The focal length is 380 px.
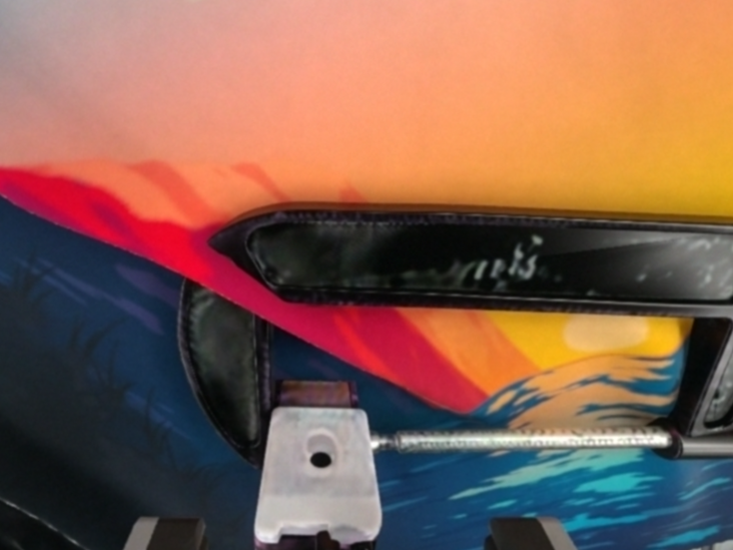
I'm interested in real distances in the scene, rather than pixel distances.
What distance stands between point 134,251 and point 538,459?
26.3cm

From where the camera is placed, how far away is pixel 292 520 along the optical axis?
5.26 inches

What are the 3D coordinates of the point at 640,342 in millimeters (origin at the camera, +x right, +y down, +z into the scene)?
(133, 33, 212)

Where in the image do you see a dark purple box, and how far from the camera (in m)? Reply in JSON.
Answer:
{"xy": [331, 527], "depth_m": 0.134}

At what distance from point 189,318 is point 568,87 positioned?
0.612 feet

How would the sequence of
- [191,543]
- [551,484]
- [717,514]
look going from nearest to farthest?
1. [191,543]
2. [551,484]
3. [717,514]

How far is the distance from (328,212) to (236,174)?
4.5 centimetres

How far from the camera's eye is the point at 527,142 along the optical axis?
17.4cm

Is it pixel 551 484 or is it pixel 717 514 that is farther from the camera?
pixel 717 514

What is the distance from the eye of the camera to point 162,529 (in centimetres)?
8.3

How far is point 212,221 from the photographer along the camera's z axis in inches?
6.18

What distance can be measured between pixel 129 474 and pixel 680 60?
13.77 inches

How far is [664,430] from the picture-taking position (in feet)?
0.775

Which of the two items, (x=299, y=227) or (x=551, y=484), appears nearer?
(x=299, y=227)

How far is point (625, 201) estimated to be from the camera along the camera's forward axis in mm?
192

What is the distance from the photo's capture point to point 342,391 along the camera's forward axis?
20.5 centimetres

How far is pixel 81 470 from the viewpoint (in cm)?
21.9

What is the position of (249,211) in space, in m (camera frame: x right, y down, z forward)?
(-0.052, -0.028, 0.162)
